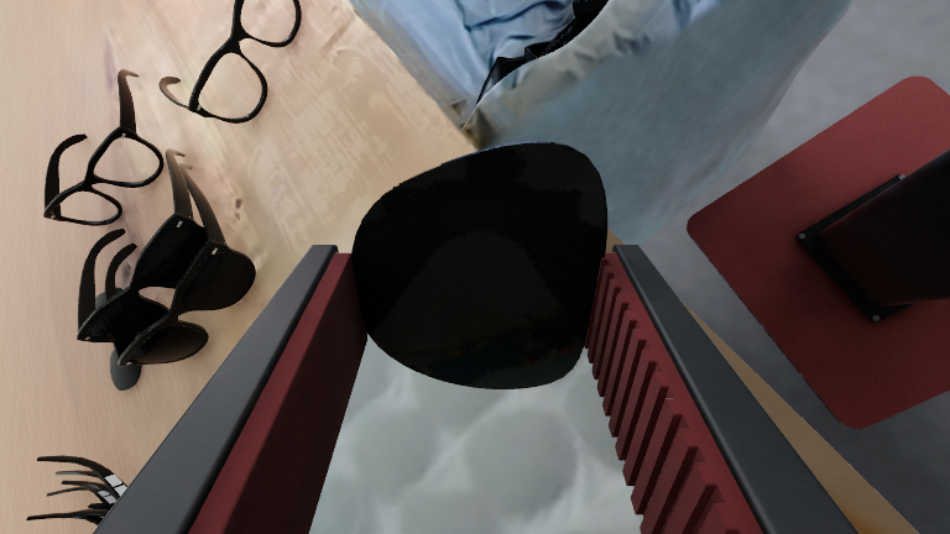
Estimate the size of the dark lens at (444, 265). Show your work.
Real size ≈ 4.4 cm
Edges: (352, 265), (599, 265)
Size in pixels = 599 - 352 = 247 px
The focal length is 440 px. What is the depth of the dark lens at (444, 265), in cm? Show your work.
Depth = focal length * real size / size in pixels = 440 * 4.4 / 247 = 7.8 cm
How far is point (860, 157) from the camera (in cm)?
80.1
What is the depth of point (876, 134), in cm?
79.6
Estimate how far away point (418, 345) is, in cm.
8.8
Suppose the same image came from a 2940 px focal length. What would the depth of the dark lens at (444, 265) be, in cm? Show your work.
Depth = focal length * real size / size in pixels = 2940 * 4.4 / 247 = 52.4 cm
